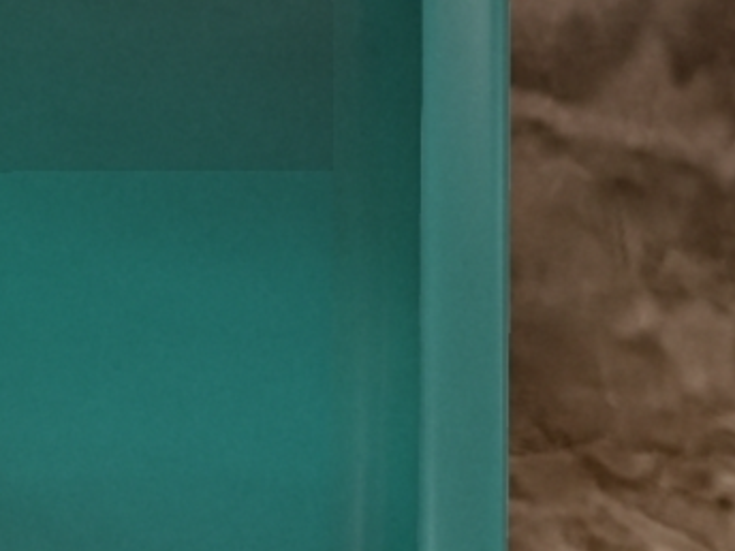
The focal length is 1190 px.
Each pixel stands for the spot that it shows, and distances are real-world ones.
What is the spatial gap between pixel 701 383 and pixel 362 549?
62mm

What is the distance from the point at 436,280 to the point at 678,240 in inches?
5.99

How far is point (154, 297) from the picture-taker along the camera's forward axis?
19.9cm

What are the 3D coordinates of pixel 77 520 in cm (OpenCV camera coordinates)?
(-4.8, 4.1, 20.0)

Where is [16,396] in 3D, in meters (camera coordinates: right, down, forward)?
(-0.059, 0.020, 0.201)

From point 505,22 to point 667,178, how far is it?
0.151m

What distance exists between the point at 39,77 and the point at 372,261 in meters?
0.065

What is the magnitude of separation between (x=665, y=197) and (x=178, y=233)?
8.1 centimetres

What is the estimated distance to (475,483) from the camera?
0.172 feet

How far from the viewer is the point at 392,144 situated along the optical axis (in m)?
0.193

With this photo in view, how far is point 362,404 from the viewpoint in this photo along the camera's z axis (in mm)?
195

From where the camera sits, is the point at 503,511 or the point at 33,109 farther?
the point at 33,109

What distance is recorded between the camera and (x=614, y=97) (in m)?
0.198

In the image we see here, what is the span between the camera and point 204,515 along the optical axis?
198 mm

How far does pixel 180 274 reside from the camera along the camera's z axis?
0.652ft

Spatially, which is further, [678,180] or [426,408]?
[678,180]

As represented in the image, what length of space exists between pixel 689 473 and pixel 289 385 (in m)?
0.067

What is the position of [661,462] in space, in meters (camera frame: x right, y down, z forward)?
(0.048, 0.031, 0.197)

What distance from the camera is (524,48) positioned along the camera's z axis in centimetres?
19.9

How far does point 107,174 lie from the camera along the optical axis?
20.0cm
